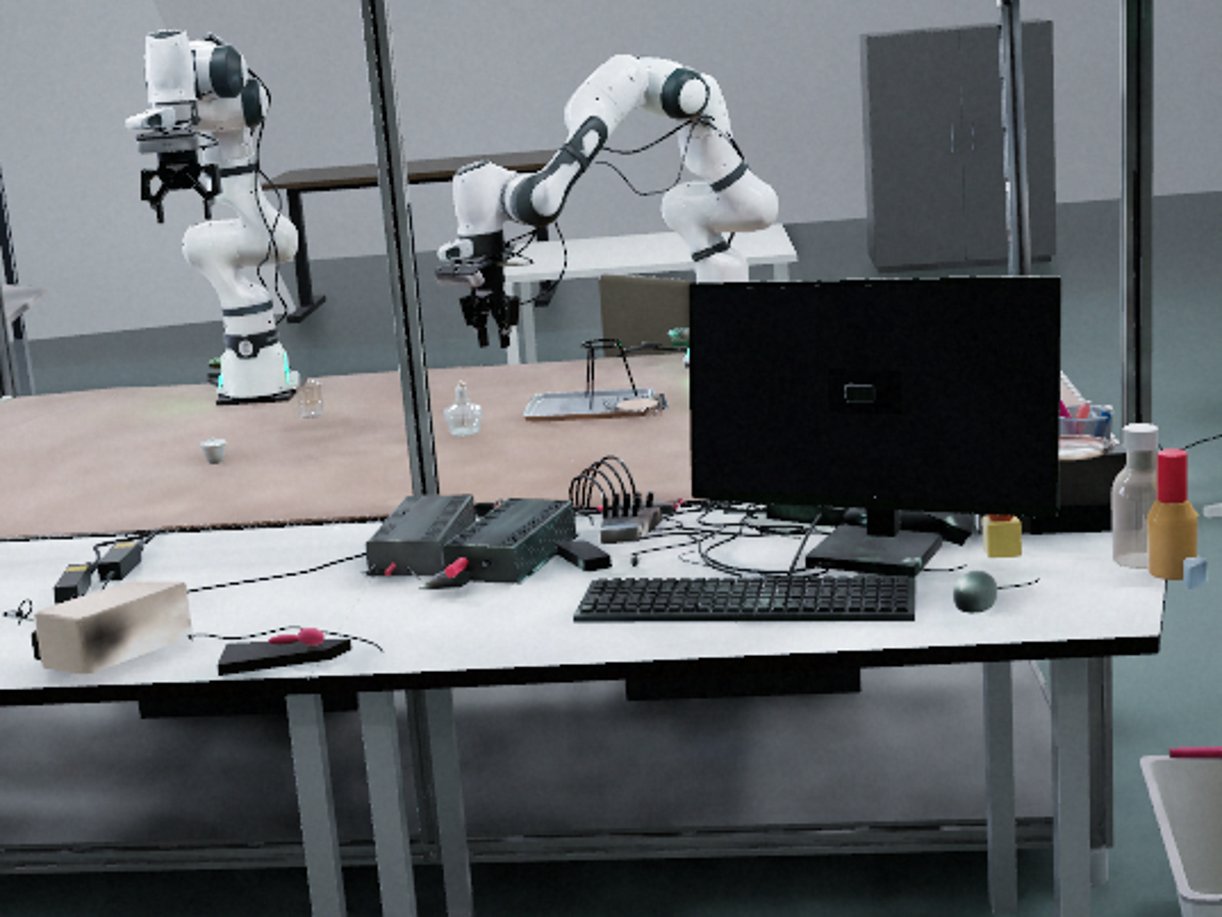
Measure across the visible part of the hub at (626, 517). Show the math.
Physical span ~ 9.5 cm
Edges: (600, 521), (659, 514)
Apparent span = sqrt((659 - 600)**2 + (521 - 514)**2) = 59 px
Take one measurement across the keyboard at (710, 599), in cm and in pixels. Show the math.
Physical span ~ 45.0 cm
Edges: (580, 601), (914, 597)
Apparent span = sqrt((914 - 580)**2 + (601 - 597)**2) = 334 px
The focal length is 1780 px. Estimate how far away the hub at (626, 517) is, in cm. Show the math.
Depth = focal length * physical span / apparent span = 1780 * 9.5 / 59 = 286.6 cm
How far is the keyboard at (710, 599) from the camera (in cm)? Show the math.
Depth = focal length * physical span / apparent span = 1780 * 45.0 / 334 = 239.8 cm
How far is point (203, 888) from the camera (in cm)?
332.3
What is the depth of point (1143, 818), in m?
3.266
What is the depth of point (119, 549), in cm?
286.5
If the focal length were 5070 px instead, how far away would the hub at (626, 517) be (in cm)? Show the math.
Depth = focal length * physical span / apparent span = 5070 * 9.5 / 59 = 816.4 cm
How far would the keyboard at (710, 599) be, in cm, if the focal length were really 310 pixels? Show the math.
Depth = focal length * physical span / apparent span = 310 * 45.0 / 334 = 41.8 cm
